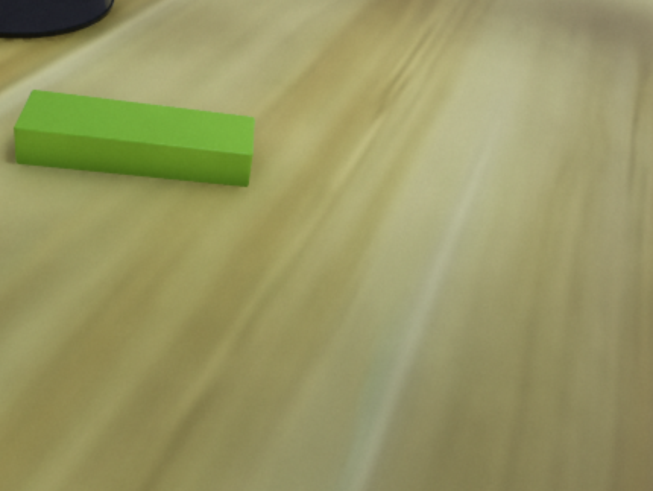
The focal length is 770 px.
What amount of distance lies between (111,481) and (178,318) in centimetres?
5.0

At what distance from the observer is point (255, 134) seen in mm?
293

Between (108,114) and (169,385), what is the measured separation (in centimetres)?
10.2

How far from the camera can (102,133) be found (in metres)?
0.253

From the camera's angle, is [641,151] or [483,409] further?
[641,151]

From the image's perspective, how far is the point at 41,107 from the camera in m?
0.258

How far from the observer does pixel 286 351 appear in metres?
0.217

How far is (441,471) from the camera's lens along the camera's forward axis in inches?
7.73

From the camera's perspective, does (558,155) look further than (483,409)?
Yes

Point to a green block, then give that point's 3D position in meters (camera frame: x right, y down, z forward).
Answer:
[123,142], at (-0.064, -0.033, 0.253)

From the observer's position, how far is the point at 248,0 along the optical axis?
0.379m

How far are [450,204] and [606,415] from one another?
9.6 centimetres

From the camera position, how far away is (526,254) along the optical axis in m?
0.266

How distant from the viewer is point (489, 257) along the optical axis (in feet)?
0.859

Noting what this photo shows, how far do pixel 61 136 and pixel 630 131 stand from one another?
0.249 metres

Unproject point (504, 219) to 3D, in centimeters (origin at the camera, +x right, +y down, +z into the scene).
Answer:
(6.6, -0.9, 28.0)

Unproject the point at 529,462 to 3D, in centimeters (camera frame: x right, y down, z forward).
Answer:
(5.3, 5.7, 20.2)

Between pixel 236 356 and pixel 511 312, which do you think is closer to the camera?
pixel 236 356
